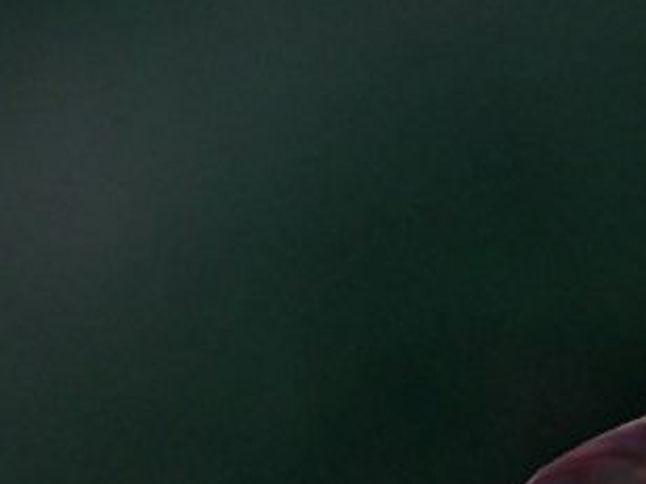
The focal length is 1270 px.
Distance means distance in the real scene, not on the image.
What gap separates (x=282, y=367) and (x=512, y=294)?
0.016 m

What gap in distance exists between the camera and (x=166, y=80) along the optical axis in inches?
2.96

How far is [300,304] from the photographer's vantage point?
0.272 ft

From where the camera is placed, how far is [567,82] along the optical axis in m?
0.076

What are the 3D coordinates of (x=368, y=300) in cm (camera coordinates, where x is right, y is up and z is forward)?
(0.3, -0.4, 8.3)

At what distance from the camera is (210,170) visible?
7.8 cm

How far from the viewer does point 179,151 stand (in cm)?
7.8

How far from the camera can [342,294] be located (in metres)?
0.083

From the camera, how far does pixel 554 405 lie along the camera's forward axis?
0.285 feet

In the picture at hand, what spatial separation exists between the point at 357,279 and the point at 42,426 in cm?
2.5

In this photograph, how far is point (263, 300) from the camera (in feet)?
0.271

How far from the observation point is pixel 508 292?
8.3cm

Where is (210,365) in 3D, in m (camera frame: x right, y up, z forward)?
(-0.008, -0.008, 0.085)

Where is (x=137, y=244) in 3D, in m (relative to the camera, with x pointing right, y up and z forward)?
(-0.012, 0.000, 0.081)
